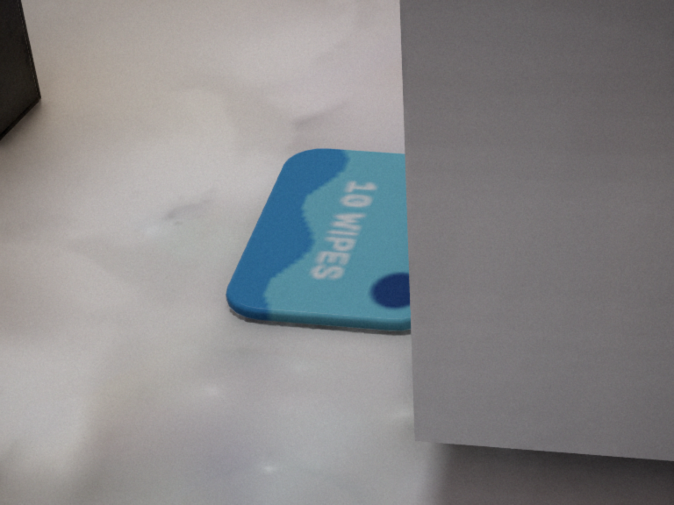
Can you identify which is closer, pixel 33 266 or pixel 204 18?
pixel 33 266

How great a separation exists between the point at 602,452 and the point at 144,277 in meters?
0.170

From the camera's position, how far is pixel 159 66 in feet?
2.898

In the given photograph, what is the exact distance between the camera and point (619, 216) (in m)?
0.624

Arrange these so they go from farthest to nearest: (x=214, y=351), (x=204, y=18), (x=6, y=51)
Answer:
(x=204, y=18), (x=6, y=51), (x=214, y=351)

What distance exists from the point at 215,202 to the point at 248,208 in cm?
1.1

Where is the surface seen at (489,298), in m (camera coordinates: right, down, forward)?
(0.038, 0.011, 0.644)

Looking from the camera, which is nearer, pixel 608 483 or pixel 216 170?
pixel 608 483

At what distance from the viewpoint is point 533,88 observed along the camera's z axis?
610 mm

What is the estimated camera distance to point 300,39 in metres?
0.896

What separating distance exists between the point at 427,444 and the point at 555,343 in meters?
0.062

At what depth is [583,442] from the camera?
0.662m

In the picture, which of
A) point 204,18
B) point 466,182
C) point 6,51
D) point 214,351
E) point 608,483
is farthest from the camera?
point 204,18

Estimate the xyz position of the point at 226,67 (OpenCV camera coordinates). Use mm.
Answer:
(-37, -63, 881)

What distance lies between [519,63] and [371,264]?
0.544 feet

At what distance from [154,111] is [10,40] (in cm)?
5.3

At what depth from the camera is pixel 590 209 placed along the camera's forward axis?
24.61 inches

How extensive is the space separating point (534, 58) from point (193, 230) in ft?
0.688

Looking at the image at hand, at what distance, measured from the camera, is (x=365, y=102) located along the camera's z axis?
85.5cm

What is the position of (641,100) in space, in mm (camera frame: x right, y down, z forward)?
(71, -36, 607)

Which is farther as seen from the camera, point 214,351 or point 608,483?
point 214,351

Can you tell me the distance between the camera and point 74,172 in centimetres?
82.5

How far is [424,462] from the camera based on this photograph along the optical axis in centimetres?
68.7
